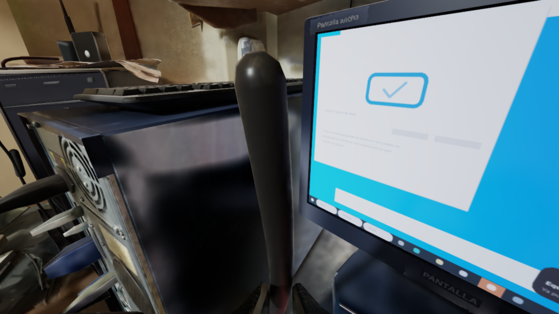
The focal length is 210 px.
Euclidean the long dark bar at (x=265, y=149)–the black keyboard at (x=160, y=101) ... 18cm.
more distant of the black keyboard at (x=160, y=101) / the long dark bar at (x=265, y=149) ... The black keyboard.
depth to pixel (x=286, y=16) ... 67cm.
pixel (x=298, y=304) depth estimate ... 8cm.
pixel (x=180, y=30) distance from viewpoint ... 71cm.
